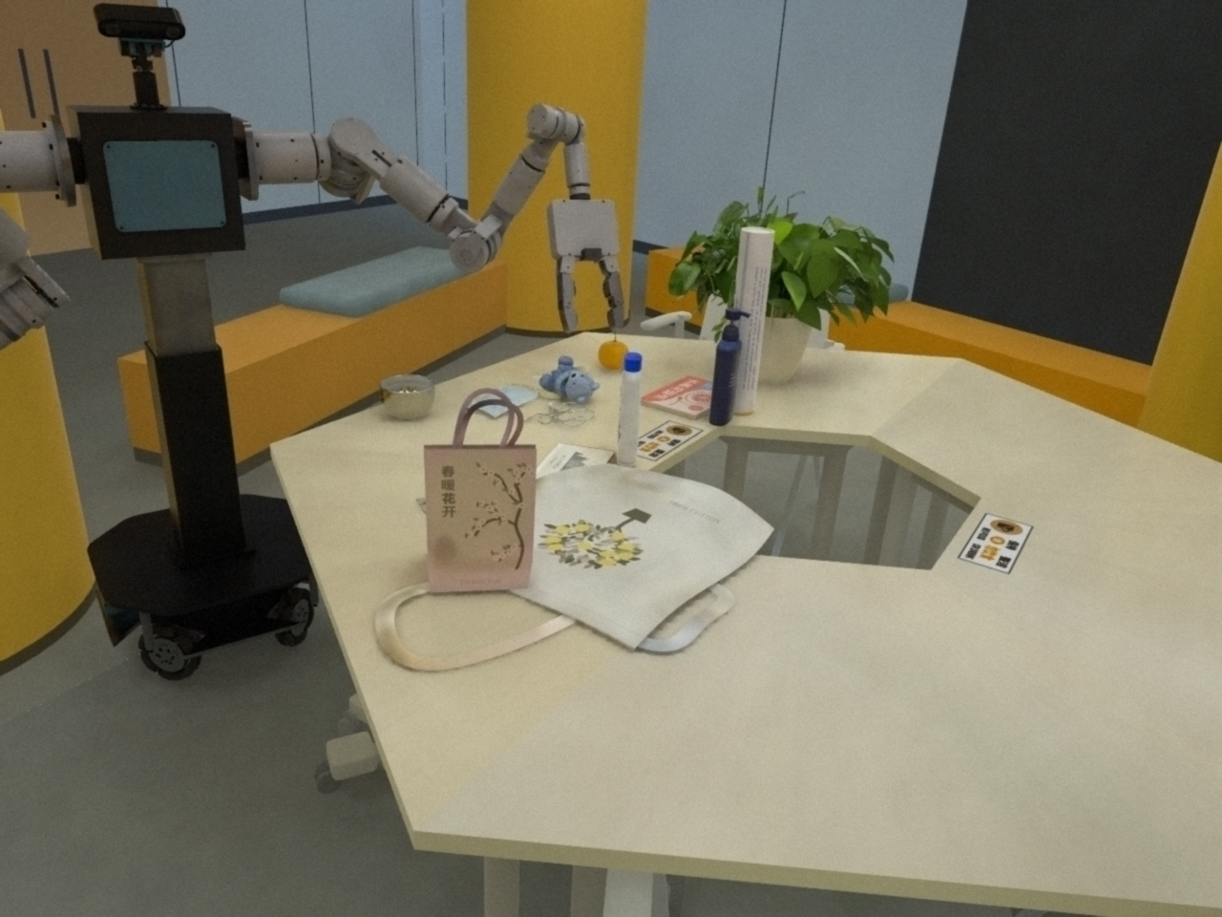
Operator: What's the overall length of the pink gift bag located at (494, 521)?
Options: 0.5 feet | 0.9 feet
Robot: 0.9 feet
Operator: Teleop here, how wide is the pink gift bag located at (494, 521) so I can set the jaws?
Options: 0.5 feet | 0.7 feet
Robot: 0.5 feet
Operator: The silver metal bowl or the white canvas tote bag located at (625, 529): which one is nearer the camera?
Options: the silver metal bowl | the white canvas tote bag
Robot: the white canvas tote bag
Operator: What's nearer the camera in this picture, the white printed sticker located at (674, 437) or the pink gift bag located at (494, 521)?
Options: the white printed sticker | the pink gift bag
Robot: the pink gift bag
